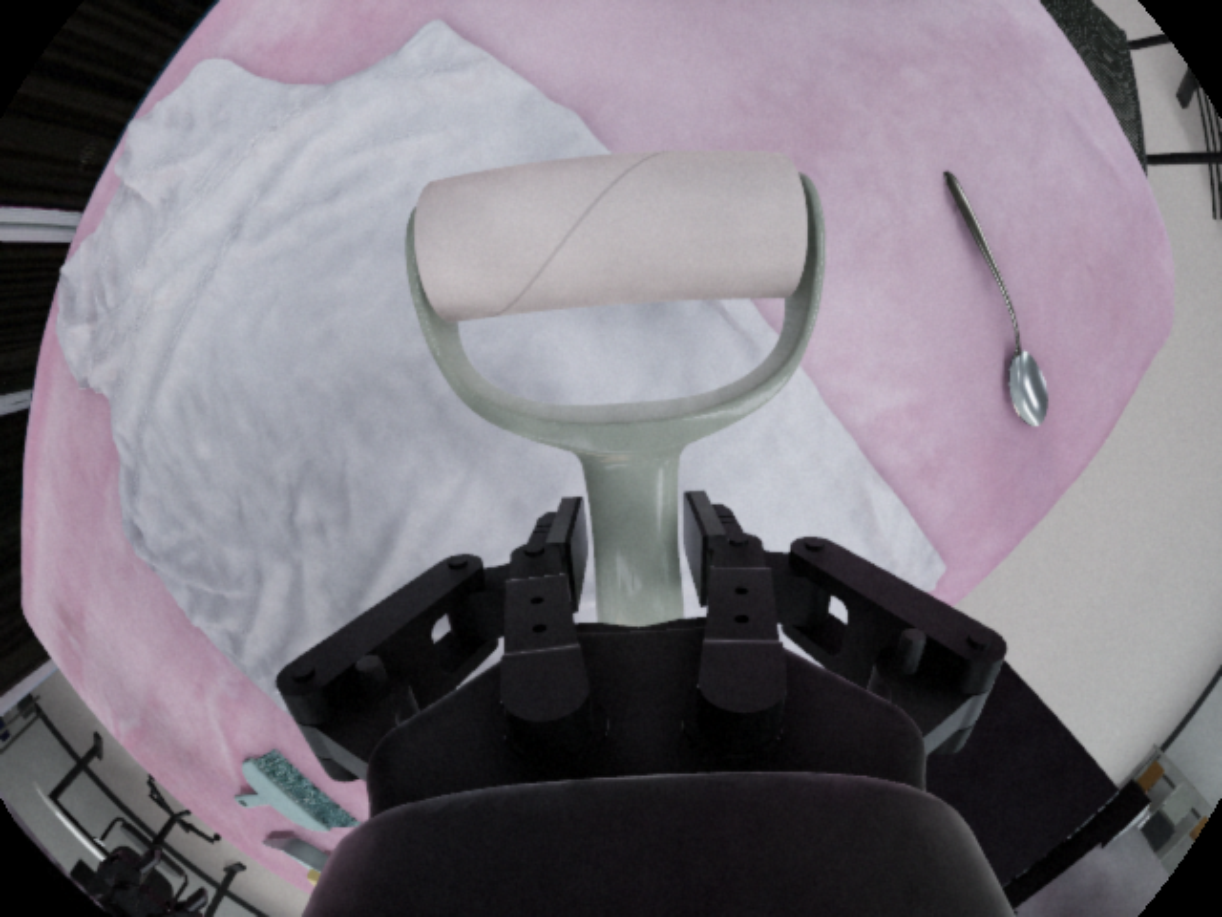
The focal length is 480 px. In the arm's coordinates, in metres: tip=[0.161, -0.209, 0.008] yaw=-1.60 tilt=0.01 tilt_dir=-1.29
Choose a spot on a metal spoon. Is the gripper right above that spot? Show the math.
Metal spoon: at (1032, 407)
Spot straight below the gripper: (628, 458)
Gap right in the image ≈ 0.258 m
Gap up in the image ≈ 0.020 m
Image right, in the arm's axes = (cos(yaw), sin(yaw)) = (cos(-1.60), sin(-1.60)) = (-0.029, -1.000)
Image up, in the arm's axes = (-sin(yaw), cos(yaw)) = (1.000, -0.029)
Move = gap right × image right + gap up × image up = 0.258 × (-0.029, -1.000) + 0.020 × (1.000, -0.029) = (0.013, -0.259) m
Goal = tip + move = (0.161, -0.209) + (0.013, -0.259) = (0.174, -0.468) m
Length of the move = √(0.013² + (-0.259)²) = 0.259 m
Lined up (within 0.02 m)? 0.259 ≥ 0.02, so no
